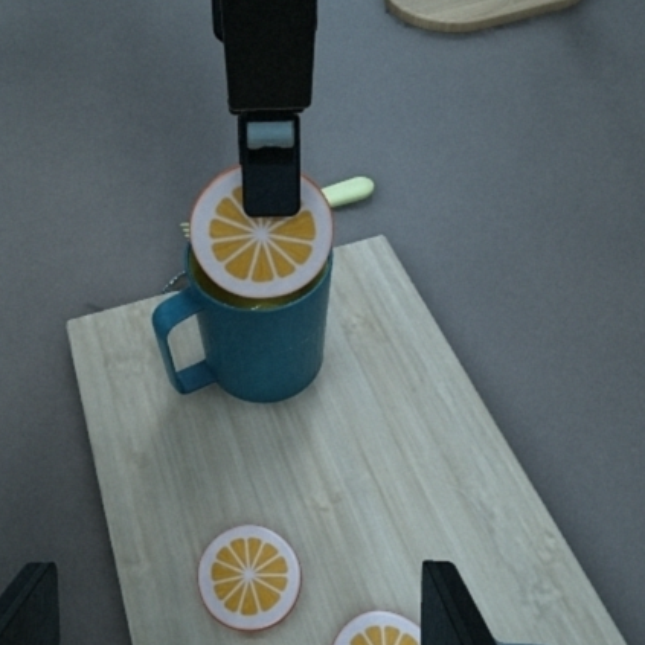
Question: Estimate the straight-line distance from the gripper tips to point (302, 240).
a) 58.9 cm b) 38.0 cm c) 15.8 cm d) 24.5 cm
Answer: c

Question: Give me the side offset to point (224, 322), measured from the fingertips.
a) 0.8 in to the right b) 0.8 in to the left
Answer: b

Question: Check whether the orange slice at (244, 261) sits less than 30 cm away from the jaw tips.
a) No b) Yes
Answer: b

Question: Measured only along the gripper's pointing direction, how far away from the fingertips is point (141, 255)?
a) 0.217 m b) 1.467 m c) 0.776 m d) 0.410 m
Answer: d

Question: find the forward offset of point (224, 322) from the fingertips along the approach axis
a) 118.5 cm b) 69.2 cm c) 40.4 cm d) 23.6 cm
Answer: d

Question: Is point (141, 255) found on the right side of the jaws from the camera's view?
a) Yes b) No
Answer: b

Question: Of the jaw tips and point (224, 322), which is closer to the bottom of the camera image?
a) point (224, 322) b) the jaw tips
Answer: b

